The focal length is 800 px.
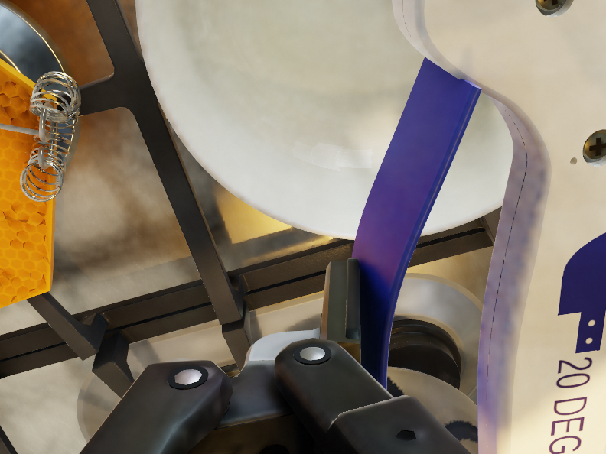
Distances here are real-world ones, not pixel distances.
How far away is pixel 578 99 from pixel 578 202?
0.78 inches

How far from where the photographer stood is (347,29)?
1.134ft

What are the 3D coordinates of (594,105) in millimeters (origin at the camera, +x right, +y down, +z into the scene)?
(51, -21, 138)

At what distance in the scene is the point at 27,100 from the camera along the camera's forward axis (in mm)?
349

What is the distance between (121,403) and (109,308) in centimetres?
34.3

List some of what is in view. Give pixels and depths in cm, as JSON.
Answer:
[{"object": "coiled wire utensil", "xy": [38, 109], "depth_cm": 31.8}]

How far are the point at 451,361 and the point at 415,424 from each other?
40.8 cm

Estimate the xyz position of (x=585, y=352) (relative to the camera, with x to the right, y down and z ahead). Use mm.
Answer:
(58, 26, 160)

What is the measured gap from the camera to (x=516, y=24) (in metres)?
0.130

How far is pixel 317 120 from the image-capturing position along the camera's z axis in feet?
1.192

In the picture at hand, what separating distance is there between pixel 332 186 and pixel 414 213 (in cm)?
21.2

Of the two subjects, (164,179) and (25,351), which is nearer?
(164,179)

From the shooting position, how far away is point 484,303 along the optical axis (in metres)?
0.166

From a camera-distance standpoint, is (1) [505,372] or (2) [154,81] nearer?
(1) [505,372]

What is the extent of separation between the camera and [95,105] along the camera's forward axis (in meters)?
0.359

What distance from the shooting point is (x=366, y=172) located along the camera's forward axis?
0.361 m

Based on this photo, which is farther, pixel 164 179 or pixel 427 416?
pixel 164 179

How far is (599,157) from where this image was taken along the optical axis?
0.471 feet
